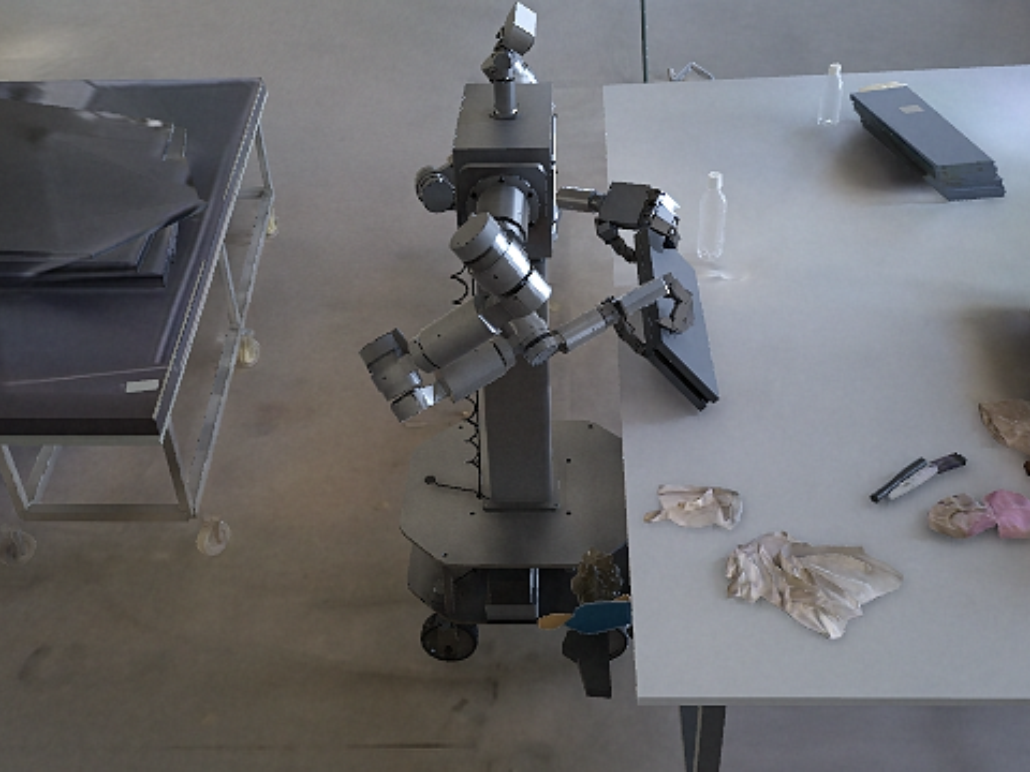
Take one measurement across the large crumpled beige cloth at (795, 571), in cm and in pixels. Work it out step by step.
Real span ≈ 22.6 cm
Edges: (736, 547), (869, 602)
Span in pixels = √((869 − 736)² + (602 − 547)²) = 144 px
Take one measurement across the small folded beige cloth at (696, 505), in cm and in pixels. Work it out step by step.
Real span ≈ 13.8 cm
Edges: (663, 504), (742, 508)
Span in pixels = √((742 − 663)² + (508 − 504)²) = 79 px
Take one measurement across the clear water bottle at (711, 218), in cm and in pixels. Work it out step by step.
Real span ≈ 17.5 cm
Edges: (709, 261), (714, 189)
Span in pixels = √((714 − 709)² + (261 − 189)²) = 72 px
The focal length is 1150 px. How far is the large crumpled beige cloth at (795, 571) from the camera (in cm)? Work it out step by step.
Distance from the camera = focal length × real span ÷ span in pixels = 1150 × 22.6 ÷ 144 = 180.5 cm
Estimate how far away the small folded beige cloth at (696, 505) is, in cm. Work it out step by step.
Distance from the camera = focal length × real span ÷ span in pixels = 1150 × 13.8 ÷ 79 = 200.9 cm
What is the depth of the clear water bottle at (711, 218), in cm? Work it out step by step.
Distance from the camera = focal length × real span ÷ span in pixels = 1150 × 17.5 ÷ 72 = 279.5 cm
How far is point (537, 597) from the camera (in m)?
2.648
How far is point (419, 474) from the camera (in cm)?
273.7
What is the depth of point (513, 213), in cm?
194.6
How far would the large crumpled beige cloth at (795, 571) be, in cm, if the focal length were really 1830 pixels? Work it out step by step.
Distance from the camera = focal length × real span ÷ span in pixels = 1830 × 22.6 ÷ 144 = 287.2 cm
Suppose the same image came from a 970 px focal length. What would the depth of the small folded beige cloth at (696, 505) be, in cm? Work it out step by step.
Distance from the camera = focal length × real span ÷ span in pixels = 970 × 13.8 ÷ 79 = 169.4 cm
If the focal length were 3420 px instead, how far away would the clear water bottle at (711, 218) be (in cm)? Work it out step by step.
Distance from the camera = focal length × real span ÷ span in pixels = 3420 × 17.5 ÷ 72 = 831.2 cm
